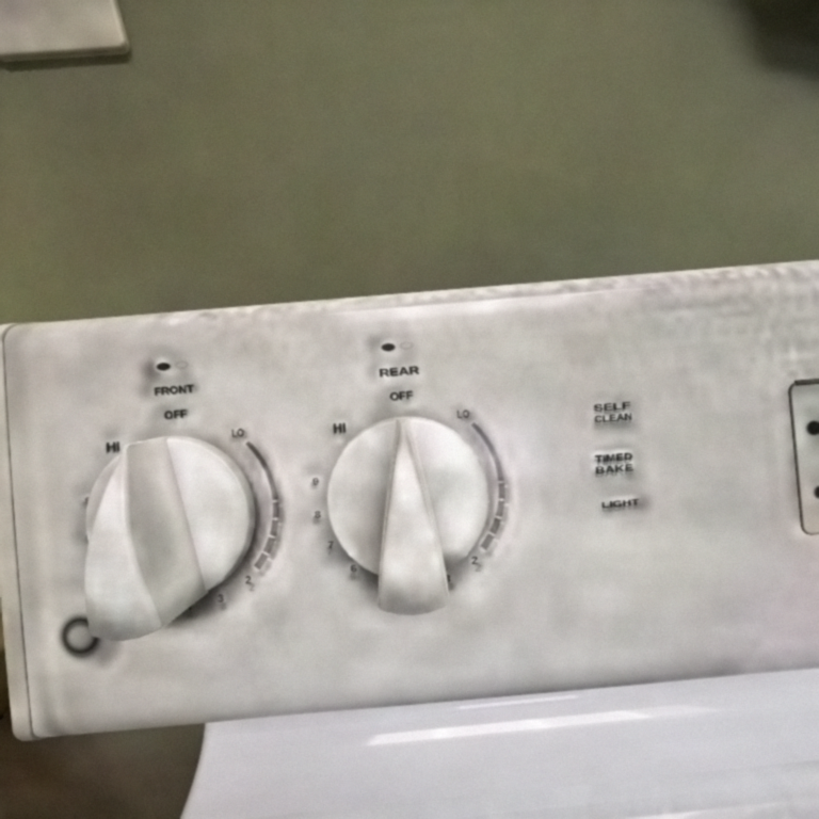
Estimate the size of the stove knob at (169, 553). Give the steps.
Physical size ~ 5.0 cm
Endpoints: (169, 436), (169, 622)
Size in pixels = 622 - 436 = 186 px
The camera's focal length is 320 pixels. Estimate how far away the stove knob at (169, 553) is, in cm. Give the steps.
Depth = focal length * physical size / size in pixels = 320 * 5.0 / 186 = 8.6 cm
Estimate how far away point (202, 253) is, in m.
0.196
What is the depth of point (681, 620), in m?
0.103
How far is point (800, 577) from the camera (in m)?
0.103
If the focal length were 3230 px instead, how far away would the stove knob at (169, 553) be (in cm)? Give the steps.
Depth = focal length * physical size / size in pixels = 3230 * 5.0 / 186 = 86.8 cm
